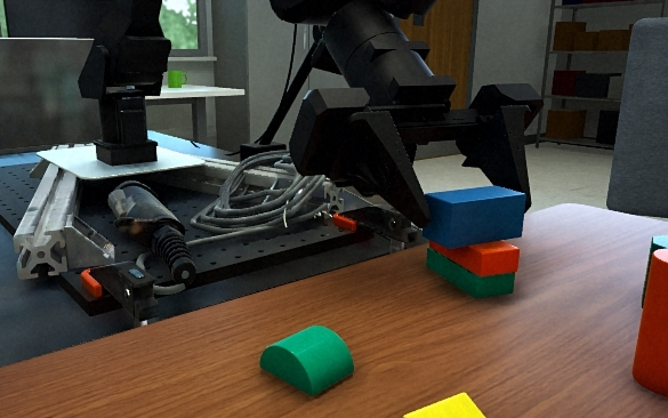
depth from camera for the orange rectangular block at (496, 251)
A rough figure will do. 14 inches
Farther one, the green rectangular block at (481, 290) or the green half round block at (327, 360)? the green rectangular block
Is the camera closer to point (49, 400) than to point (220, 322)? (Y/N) Y
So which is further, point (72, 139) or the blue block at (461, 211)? point (72, 139)
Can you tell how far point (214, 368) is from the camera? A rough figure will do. 11 inches
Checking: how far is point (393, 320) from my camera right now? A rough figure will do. 13 inches
